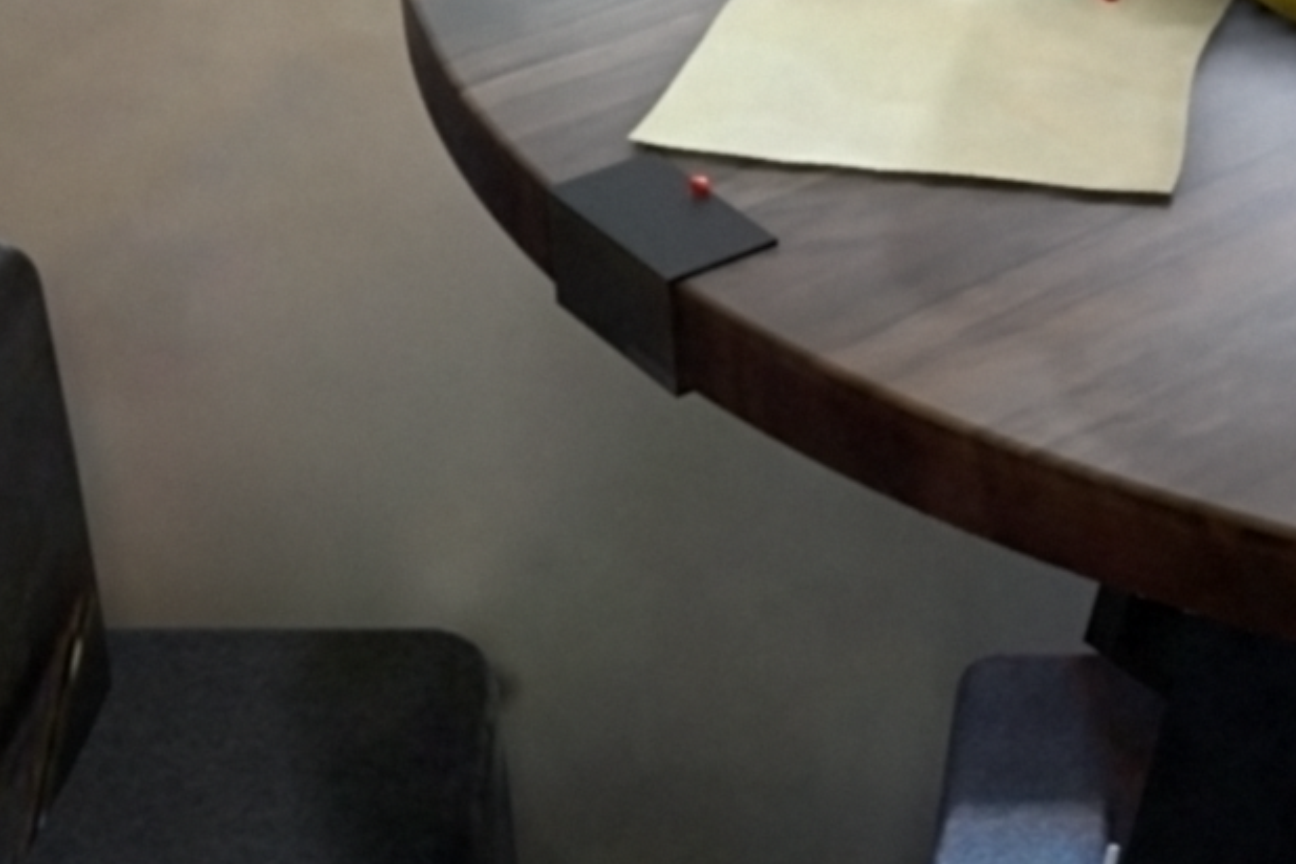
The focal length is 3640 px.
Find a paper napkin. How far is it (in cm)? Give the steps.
Pixel: (909, 97)
Edges: (717, 17), (1190, 79)
Apparent span = sqrt((1190 - 717)^2 + (79 - 17)^2) = 477 px
True span: about 11.4 cm
Distance from the camera = focal length * true span / apparent span = 3640 * 11.4 / 477 = 87.0 cm
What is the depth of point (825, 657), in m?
1.902
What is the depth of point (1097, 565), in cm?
68.5
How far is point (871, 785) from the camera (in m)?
1.939
